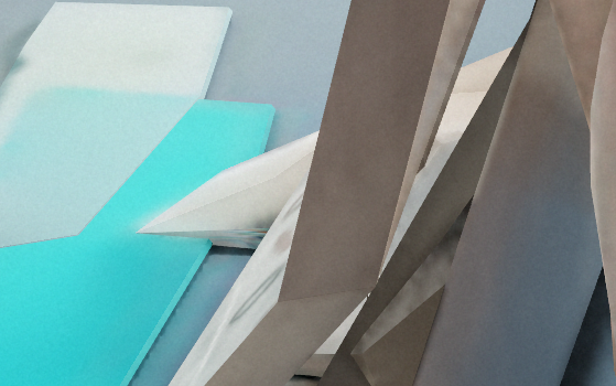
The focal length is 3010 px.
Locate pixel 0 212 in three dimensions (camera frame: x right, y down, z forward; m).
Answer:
(-0.042, 0.003, 0.408)

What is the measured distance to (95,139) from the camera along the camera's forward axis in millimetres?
424

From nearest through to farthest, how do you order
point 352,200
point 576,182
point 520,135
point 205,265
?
point 352,200 → point 520,135 → point 576,182 → point 205,265

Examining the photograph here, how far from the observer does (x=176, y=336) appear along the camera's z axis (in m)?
0.385

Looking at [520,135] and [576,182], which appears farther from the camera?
[576,182]

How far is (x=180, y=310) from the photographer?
1.280 ft

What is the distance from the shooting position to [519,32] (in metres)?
0.449

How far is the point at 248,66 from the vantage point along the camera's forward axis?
44.3 cm

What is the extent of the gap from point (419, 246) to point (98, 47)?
0.311 feet

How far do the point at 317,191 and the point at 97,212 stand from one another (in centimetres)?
12.9

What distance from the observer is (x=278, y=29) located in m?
0.452

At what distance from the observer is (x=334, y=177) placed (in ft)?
0.927

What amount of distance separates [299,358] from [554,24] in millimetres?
56

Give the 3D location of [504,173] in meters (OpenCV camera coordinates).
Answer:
(0.021, -0.002, 0.320)

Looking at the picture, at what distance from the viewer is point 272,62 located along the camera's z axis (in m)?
0.444

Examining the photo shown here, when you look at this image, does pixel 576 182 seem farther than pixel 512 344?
Yes

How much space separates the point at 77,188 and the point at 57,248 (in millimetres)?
15

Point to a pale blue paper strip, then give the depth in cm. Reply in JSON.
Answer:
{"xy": [75, 74], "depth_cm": 43.9}
